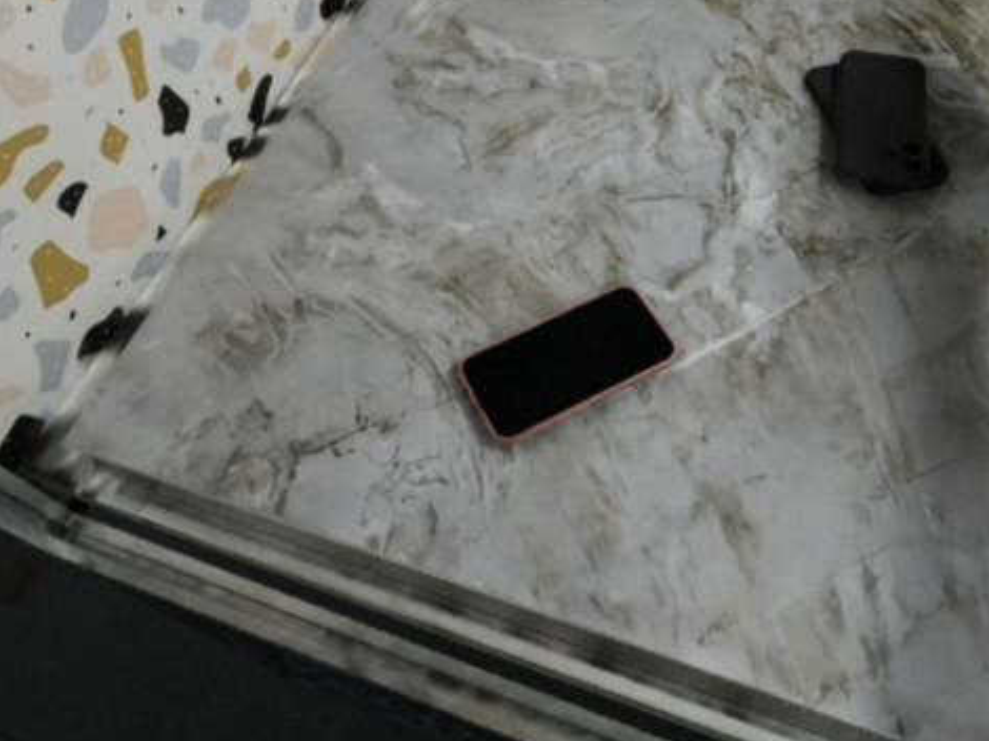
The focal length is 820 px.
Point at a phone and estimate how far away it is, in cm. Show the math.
Pixel: (600, 363)
Edge pixels: (477, 403), (652, 315)
Size in the image = √((652 - 477)² + (403 - 315)²) = 196 px
Real size ≈ 14.6 cm
Distance from the camera = focal length · real size / size in the image = 820 · 14.6 / 196 = 61.1 cm
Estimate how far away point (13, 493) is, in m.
0.52
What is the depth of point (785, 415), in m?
0.58
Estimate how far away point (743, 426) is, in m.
0.57
